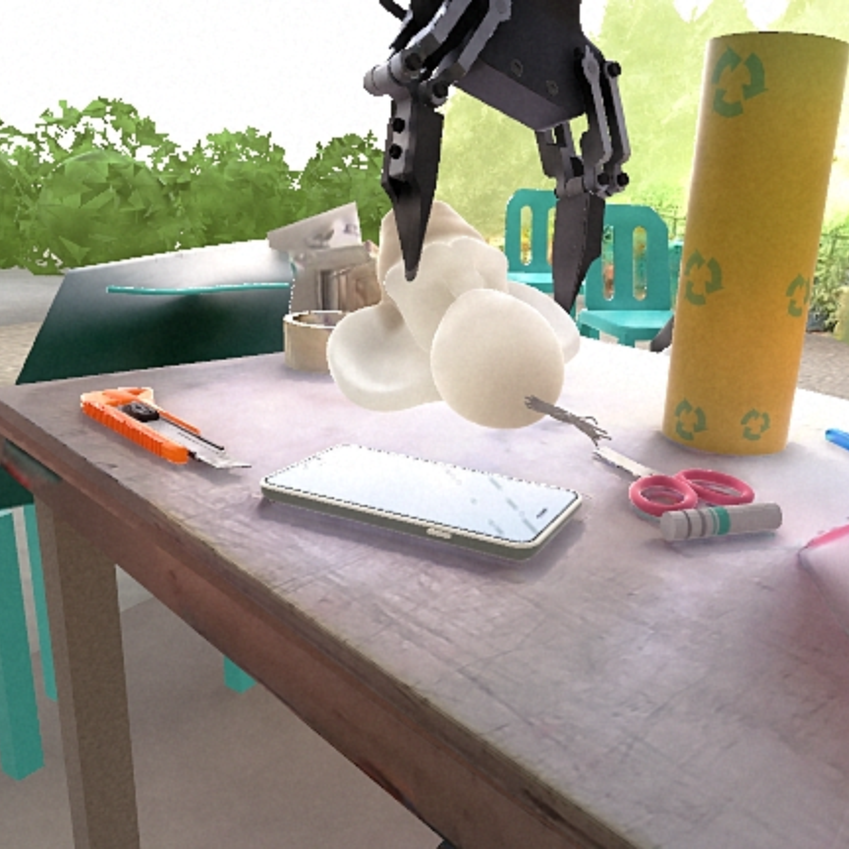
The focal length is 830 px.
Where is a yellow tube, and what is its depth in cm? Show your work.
Position in the image: (720, 354)
Opposite edges: (727, 453), (780, 31)
Apparent span = √((780 - 727)² + (453 - 31)²) = 425 px
Real span ≈ 26.6 cm
Distance from the camera = focal length × real span / apparent span = 830 × 26.6 / 425 = 51.9 cm
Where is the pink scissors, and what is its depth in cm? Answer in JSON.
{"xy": [647, 480], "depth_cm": 48.7}
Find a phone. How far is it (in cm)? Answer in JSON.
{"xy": [407, 482], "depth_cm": 44.4}
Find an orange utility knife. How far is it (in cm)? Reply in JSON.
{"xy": [179, 435], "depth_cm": 51.1}
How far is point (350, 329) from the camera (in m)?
0.33
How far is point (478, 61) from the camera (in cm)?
31.5
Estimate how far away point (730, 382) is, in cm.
55.6
